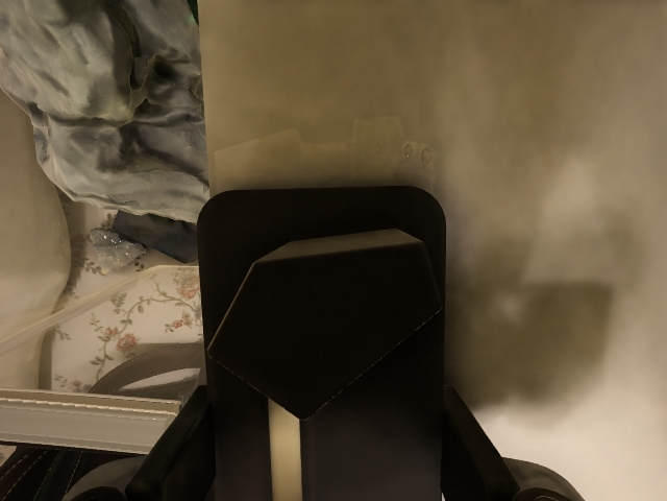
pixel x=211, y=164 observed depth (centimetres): 9.4
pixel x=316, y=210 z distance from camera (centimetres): 8.0
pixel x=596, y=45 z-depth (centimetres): 8.6
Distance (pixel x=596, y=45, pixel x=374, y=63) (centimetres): 5.6
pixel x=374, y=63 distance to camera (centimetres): 8.9
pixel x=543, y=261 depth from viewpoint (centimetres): 9.3
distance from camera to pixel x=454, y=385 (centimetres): 9.8
